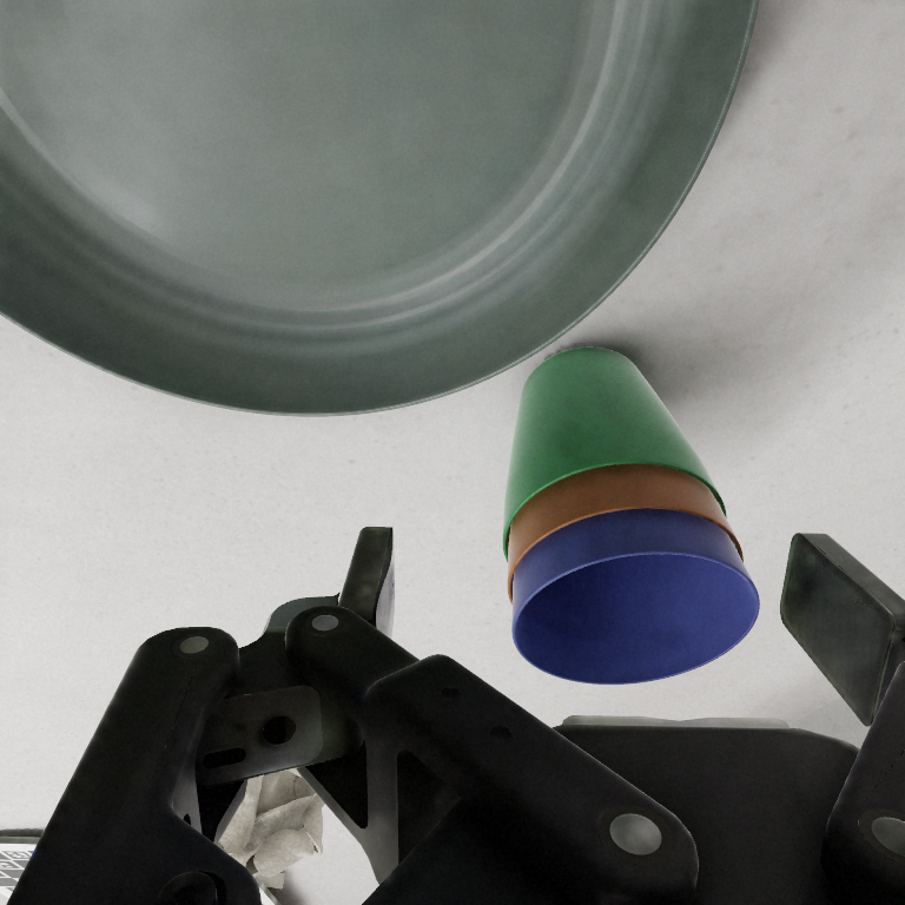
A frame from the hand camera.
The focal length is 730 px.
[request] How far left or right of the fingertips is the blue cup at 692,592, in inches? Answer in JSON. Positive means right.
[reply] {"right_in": 2.2}
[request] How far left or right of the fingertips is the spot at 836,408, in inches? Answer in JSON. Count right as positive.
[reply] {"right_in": 5.5}
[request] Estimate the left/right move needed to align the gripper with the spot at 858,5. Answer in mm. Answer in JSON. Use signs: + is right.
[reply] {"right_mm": 88}
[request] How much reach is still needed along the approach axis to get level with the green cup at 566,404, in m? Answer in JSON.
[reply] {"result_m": 0.096}
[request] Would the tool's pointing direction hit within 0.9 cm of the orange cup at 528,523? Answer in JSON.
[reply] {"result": false}
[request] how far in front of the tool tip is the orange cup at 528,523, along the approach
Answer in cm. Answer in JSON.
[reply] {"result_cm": 6.0}
